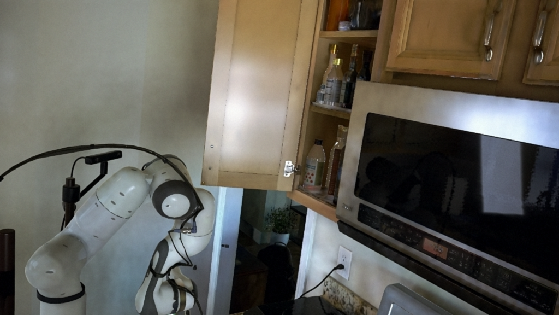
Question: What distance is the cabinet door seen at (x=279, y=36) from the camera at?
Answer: 146 centimetres.

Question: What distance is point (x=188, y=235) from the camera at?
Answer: 118 centimetres.

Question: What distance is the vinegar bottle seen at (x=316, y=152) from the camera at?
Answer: 156 centimetres.

